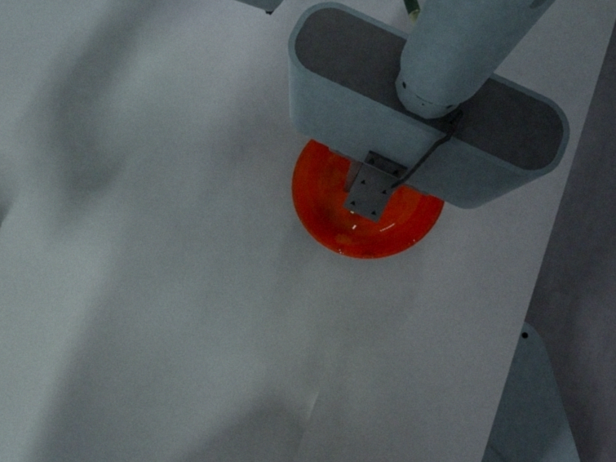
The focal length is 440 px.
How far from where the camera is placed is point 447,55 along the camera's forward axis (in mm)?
179

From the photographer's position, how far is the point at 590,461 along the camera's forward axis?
3.712ft

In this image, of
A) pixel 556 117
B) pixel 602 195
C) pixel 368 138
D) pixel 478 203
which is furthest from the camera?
pixel 602 195

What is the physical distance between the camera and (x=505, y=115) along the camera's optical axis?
0.238m

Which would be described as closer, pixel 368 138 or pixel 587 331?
pixel 368 138

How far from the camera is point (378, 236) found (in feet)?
1.533

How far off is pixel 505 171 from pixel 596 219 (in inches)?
48.04

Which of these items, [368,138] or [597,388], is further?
[597,388]

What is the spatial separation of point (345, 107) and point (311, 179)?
0.229 metres

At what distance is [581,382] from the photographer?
1166 millimetres

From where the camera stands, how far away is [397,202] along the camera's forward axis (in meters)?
0.480

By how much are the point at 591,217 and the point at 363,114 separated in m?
1.248

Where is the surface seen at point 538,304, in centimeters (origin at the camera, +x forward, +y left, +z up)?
(121.1, -63.2, -20.2)

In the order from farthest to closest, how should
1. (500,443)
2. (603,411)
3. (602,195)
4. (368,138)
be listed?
(602,195)
(603,411)
(500,443)
(368,138)

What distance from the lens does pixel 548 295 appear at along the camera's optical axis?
3.980 ft

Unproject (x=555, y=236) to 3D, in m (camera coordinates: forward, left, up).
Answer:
(1.239, -0.692, -0.015)

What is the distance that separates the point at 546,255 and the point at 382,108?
1184mm

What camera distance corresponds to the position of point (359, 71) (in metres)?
0.239

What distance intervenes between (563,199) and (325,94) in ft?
4.052

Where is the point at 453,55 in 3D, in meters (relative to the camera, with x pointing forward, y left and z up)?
(0.178, -0.058, 0.070)

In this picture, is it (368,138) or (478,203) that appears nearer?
(368,138)

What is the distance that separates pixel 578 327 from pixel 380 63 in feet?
4.016

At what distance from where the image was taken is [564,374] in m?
1.174
